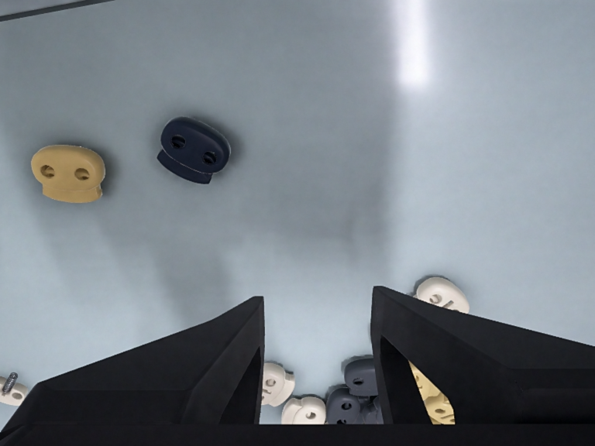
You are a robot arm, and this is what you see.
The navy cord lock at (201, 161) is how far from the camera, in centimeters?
about 13.9 cm

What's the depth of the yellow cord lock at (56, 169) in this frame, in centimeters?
about 14.1 cm

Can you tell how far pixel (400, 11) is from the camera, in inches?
about 4.9 in

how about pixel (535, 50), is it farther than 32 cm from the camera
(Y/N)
N

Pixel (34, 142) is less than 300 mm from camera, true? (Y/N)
Y

